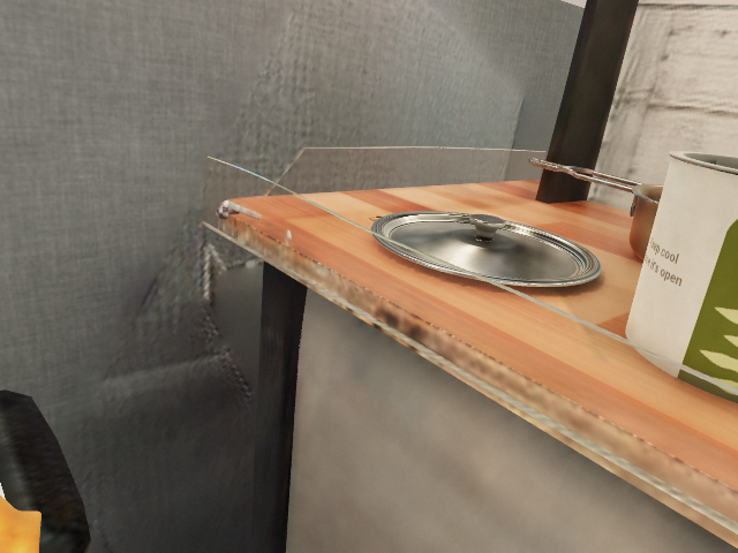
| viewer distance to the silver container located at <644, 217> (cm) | 24.0 |
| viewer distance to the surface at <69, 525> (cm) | 10.3 |
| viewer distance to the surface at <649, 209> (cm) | 23.6 |
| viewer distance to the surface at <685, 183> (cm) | 14.2 |
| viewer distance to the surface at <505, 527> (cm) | 17.0 |
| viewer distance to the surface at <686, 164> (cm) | 14.2 |
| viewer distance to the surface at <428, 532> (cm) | 19.8 |
